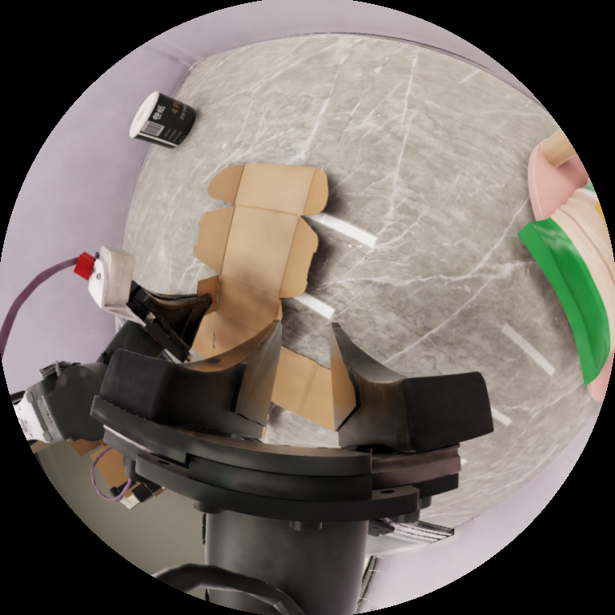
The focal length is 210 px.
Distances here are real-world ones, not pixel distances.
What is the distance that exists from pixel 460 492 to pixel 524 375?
0.813 feet

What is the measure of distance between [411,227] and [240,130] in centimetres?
28.1

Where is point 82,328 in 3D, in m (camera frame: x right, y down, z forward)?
(-0.724, 0.068, 0.413)

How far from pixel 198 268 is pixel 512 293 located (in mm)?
427

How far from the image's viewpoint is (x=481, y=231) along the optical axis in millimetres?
157

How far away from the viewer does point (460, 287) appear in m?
0.178

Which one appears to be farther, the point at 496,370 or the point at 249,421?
the point at 496,370

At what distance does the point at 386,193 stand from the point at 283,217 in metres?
0.117

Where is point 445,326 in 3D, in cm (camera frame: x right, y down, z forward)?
(14.4, 2.0, 19.1)

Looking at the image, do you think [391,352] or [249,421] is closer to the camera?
[249,421]

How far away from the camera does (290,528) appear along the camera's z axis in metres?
0.031

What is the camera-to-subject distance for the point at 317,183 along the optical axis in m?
0.200

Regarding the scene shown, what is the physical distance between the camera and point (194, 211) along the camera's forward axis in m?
0.294

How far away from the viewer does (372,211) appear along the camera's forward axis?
0.651 ft

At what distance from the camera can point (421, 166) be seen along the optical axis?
6.55 inches

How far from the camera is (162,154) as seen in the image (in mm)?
312

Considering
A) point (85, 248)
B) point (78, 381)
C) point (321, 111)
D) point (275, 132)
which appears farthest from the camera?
point (85, 248)
